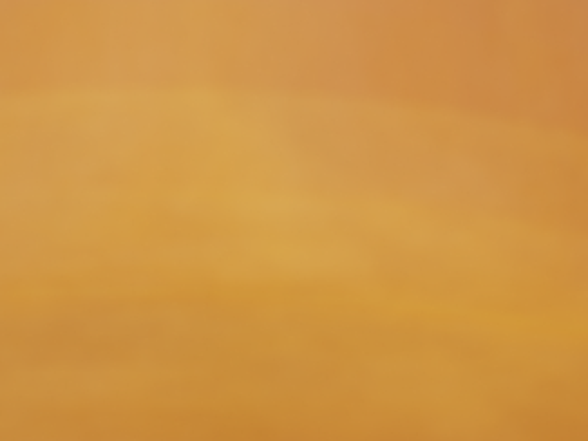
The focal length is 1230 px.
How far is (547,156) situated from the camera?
31mm

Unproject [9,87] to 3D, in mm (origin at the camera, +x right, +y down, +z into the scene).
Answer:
(-7, -3, 30)

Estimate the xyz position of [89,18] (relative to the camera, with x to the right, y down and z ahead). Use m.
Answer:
(-0.005, -0.005, 0.031)

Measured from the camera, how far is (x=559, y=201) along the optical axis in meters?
0.030

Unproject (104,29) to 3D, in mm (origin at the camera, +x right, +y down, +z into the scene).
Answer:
(-5, -5, 31)

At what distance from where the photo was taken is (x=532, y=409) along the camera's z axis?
1.10 inches

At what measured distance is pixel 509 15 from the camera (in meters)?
0.033

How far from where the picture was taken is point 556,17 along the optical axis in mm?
34

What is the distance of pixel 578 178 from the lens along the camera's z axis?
0.031 meters

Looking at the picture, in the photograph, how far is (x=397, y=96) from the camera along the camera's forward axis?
31 mm

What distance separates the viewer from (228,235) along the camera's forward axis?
1.10 inches

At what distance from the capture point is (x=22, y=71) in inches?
1.20
